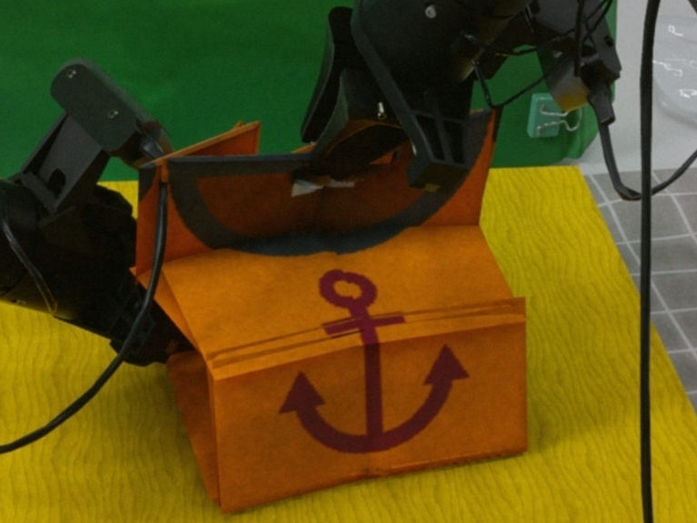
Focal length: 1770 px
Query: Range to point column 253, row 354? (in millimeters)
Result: Approximately 807 millimeters.
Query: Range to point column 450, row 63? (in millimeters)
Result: Approximately 763 millimeters.
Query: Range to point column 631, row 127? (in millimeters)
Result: Approximately 1301 millimeters.
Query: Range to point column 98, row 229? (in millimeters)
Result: Approximately 858 millimeters.
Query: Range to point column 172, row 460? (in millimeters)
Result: Approximately 858 millimeters.
